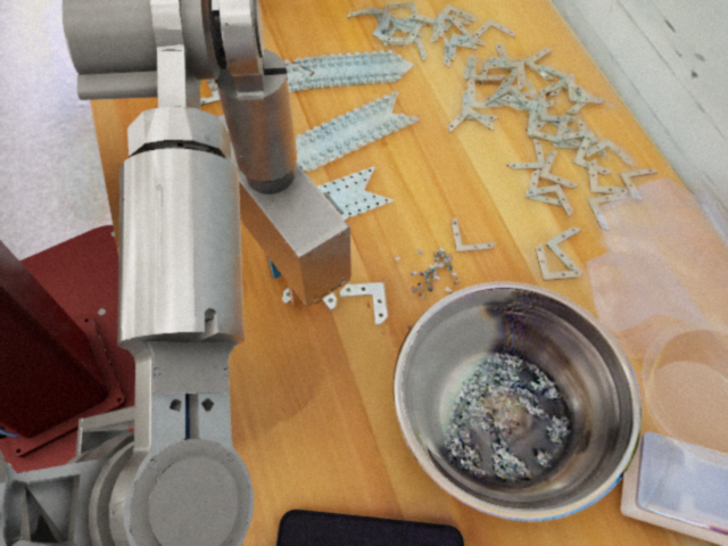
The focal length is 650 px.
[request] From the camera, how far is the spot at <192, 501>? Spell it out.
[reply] Two hundred eighty-nine millimetres.
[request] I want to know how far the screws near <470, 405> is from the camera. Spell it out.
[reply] Five hundred eighty-two millimetres.
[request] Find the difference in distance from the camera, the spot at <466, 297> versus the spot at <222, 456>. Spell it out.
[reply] Two hundred sixty-two millimetres.
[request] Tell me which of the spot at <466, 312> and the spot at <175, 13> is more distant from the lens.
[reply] The spot at <466, 312>.
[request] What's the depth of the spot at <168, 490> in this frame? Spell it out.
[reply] Two hundred eighty-three millimetres.
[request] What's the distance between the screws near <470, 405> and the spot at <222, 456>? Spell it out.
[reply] Three hundred twenty-three millimetres.
